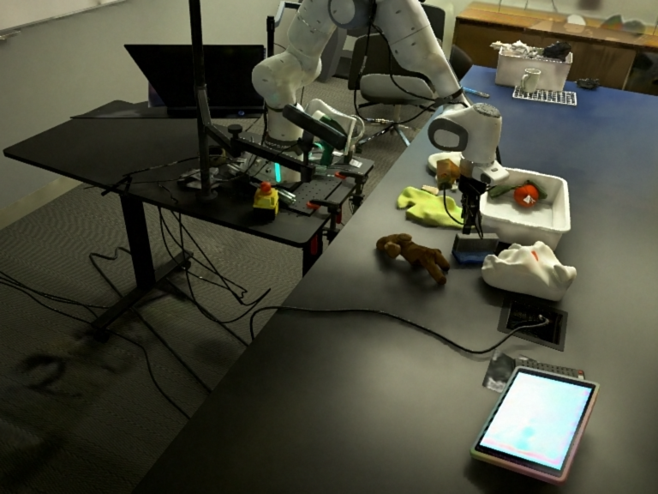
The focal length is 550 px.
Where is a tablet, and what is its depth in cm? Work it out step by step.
Pixel: (547, 403)
Endpoints: (494, 405), (582, 437)
Span in the image = √((582 − 494)² + (437 − 405)²) = 94 px
Real span ≈ 17.7 cm
Depth = focal length × real span / span in the image = 550 × 17.7 / 94 = 103.6 cm
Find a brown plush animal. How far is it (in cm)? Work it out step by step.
Pixel: (411, 252)
Endpoints: (384, 236), (446, 270)
Span in the image = √((446 − 384)² + (270 − 236)²) = 71 px
Real span ≈ 20.5 cm
Depth = focal length × real span / span in the image = 550 × 20.5 / 71 = 158.8 cm
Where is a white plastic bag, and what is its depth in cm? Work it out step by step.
Pixel: (538, 275)
Endpoints: (484, 257), (575, 277)
Span in the image = √((575 − 484)² + (277 − 257)²) = 93 px
Real span ≈ 23.7 cm
Depth = focal length × real span / span in the image = 550 × 23.7 / 93 = 140.2 cm
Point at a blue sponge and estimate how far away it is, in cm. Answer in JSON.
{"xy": [474, 257], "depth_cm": 162.6}
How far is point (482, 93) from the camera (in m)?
2.866
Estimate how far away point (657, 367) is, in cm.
132.4
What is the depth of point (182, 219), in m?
3.072
